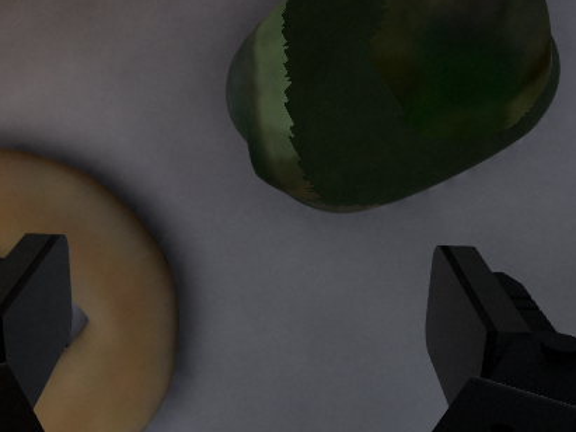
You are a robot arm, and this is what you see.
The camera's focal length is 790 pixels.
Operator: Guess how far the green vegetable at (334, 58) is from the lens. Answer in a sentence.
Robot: It's about 17.8 centimeters away.
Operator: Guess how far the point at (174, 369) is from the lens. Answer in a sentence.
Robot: It's about 25.9 centimeters away.
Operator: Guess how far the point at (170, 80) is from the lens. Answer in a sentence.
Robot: It's about 23.3 centimeters away.
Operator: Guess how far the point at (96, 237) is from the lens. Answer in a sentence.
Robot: It's about 23.5 centimeters away.
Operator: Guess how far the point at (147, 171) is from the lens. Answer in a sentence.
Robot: It's about 24.3 centimeters away.
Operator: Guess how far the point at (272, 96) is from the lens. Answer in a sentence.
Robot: It's about 18.6 centimeters away.
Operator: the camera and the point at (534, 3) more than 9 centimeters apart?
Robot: Yep
